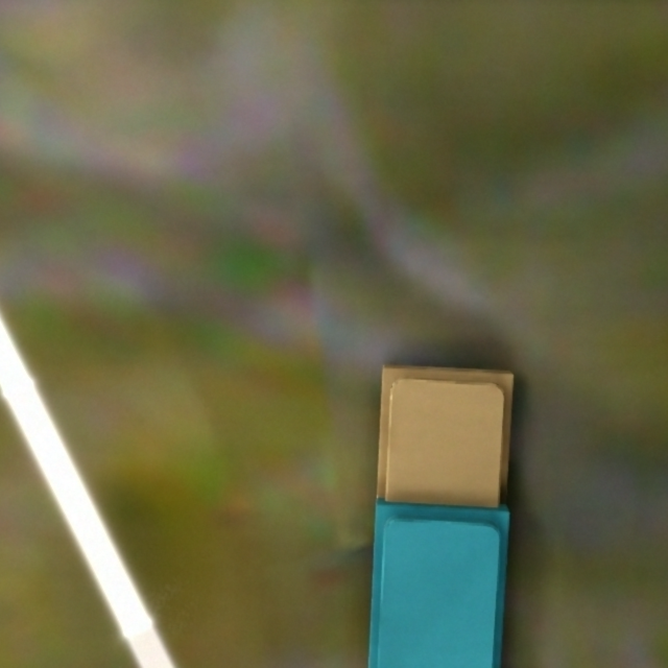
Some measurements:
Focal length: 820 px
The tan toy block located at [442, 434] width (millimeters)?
16 mm.

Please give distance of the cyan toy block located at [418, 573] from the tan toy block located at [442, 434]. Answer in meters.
0.016 m.

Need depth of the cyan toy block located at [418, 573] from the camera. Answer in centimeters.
9.5 cm.

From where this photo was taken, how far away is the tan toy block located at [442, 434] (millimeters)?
97 mm.

